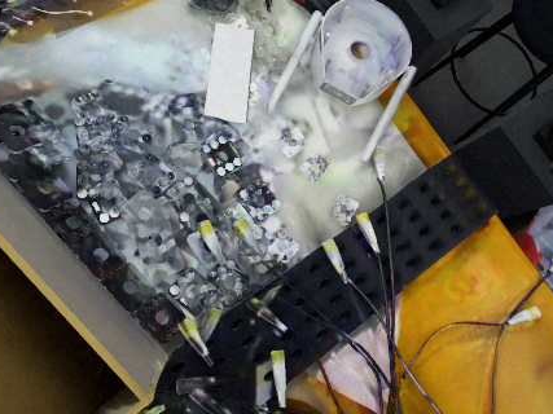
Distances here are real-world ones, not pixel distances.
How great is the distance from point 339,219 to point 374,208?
47 mm

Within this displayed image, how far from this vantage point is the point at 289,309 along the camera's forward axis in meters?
0.462

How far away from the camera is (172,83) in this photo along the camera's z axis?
51.7 centimetres

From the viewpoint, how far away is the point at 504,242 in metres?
0.572

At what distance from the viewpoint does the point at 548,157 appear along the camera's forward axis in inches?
24.64

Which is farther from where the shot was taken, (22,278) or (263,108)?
(263,108)

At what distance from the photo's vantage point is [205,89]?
525mm

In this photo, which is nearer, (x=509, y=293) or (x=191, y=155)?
(x=191, y=155)

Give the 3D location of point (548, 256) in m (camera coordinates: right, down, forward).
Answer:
(0.597, 0.110, 0.918)

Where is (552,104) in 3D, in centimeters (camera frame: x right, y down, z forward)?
(43.2, -16.1, 65.5)

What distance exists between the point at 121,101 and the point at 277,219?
0.235 metres

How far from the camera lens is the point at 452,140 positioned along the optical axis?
60.65 inches

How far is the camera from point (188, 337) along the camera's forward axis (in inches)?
16.25

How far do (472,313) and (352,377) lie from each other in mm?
182

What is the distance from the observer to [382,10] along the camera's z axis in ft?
1.811

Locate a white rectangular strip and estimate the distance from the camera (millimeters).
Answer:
(228, 70), 531 millimeters

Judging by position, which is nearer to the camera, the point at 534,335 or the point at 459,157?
the point at 534,335

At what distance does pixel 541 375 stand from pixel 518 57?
1582 mm
